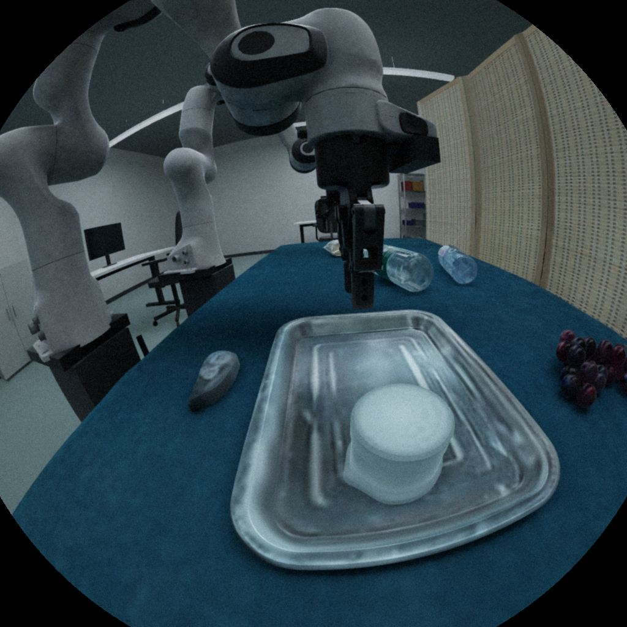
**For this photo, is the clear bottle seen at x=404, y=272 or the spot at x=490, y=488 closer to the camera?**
the spot at x=490, y=488

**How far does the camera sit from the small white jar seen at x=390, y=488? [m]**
0.097 m

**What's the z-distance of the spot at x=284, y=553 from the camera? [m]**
0.070 m

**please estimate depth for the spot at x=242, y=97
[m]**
0.169 m

